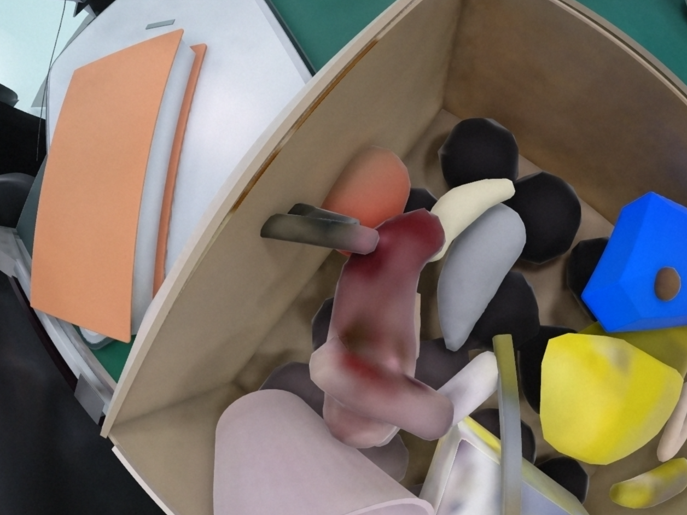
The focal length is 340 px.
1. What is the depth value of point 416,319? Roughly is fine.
14 cm
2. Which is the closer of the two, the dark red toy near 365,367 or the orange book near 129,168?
the dark red toy
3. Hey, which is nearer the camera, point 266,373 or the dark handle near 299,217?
the dark handle near 299,217
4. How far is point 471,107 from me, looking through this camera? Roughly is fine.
18 cm
